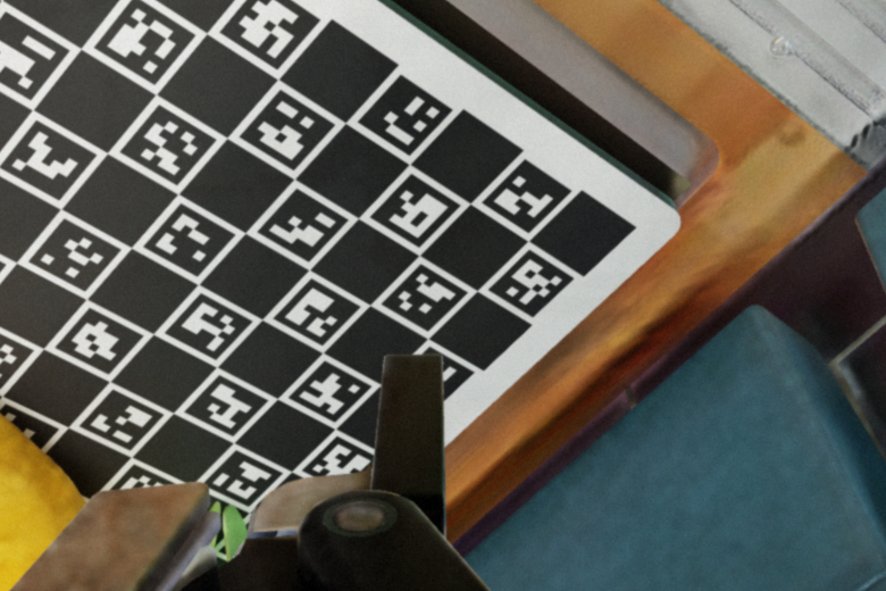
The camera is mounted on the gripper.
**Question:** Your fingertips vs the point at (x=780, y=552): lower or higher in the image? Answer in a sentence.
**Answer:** The fingertips are higher in the image.

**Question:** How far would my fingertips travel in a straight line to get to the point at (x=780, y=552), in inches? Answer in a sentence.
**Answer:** The separation between the fingertips and the point at (x=780, y=552) measures 5.1 inches.

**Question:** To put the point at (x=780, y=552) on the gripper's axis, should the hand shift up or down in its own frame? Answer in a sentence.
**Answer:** For pointing at the point at (x=780, y=552), the required vertical shift in the end effector's frame is down.

